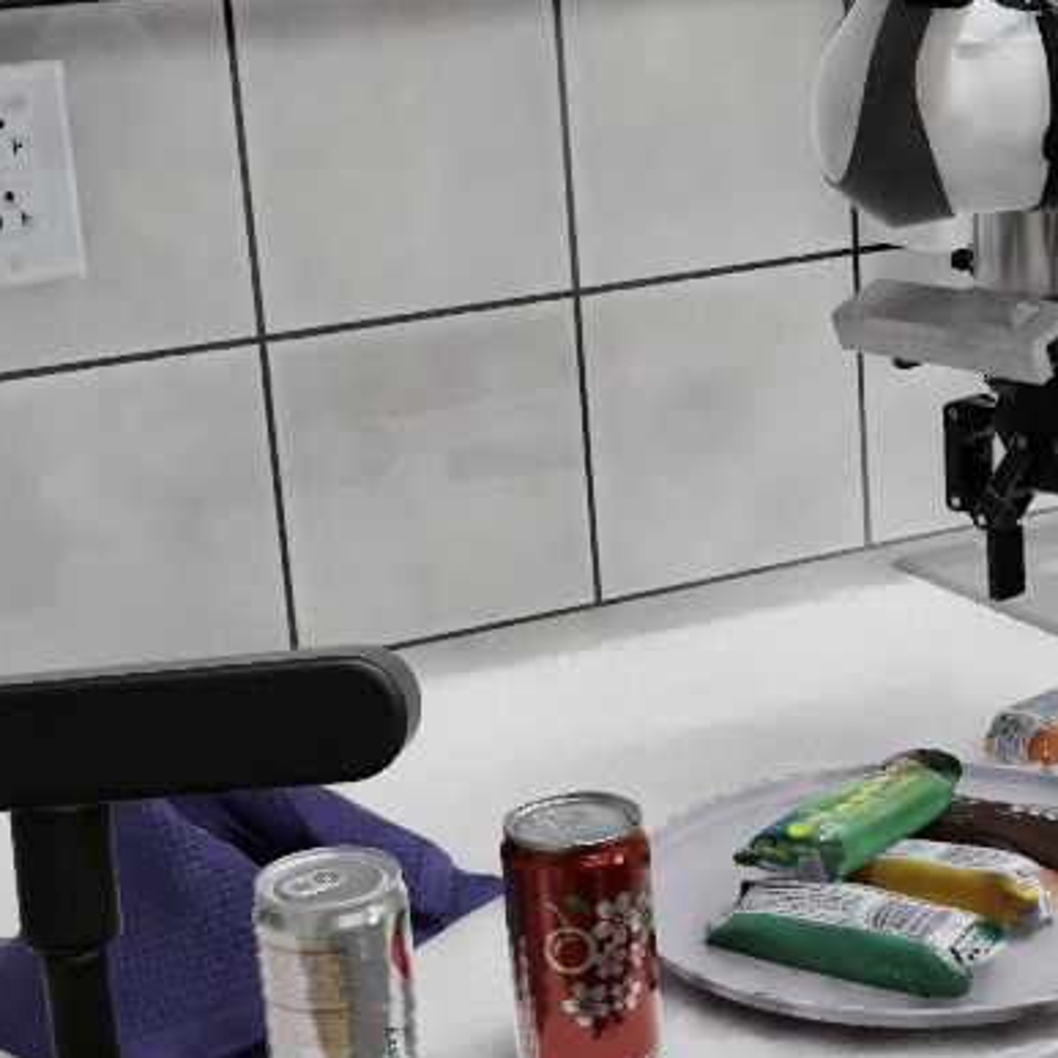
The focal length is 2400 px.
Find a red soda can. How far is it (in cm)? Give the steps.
Location: (570, 928)
Endpoints: (508, 947), (655, 937)
Span in the image = sqrt((655 - 508)^2 + (947 - 937)^2) = 147 px
True span: about 5.6 cm
Depth = focal length * true span / span in the image = 2400 * 5.6 / 147 = 91.4 cm
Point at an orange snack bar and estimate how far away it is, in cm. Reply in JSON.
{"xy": [1021, 725], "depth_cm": 121.6}
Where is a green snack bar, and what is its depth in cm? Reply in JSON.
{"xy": [843, 947], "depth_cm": 98.9}
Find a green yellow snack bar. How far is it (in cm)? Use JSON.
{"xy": [805, 832], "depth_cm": 102.5}
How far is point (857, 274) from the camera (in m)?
1.564
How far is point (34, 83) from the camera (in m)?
1.302
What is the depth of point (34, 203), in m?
1.314
